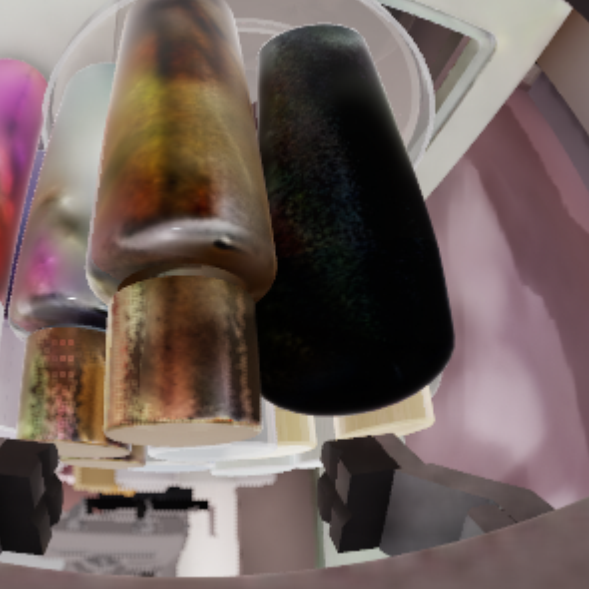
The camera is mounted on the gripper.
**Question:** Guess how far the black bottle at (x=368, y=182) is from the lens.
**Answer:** ~0.157 m

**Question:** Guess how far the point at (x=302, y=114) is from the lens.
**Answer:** ~0.173 m

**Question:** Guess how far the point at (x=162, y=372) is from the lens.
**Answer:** ~0.093 m

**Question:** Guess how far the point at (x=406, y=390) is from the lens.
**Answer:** ~0.134 m

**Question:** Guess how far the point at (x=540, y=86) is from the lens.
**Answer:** ~1.053 m

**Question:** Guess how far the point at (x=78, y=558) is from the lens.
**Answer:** ~0.240 m

